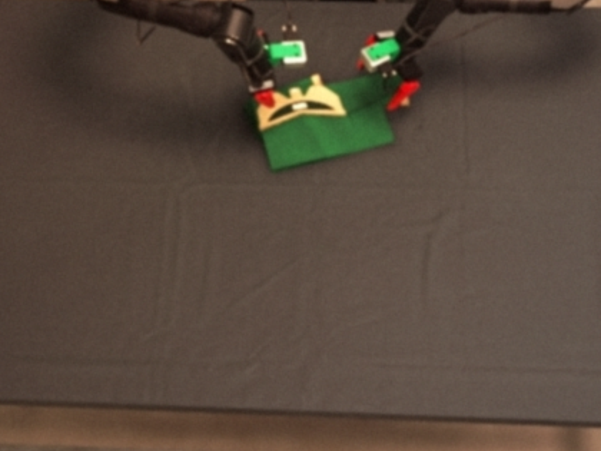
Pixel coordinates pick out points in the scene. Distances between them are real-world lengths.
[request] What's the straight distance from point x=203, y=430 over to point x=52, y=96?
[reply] 1.01 m
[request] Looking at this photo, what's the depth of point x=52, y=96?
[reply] 2.41 m
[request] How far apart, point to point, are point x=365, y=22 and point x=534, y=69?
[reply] 0.35 m
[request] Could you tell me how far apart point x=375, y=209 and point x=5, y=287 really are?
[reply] 0.68 m
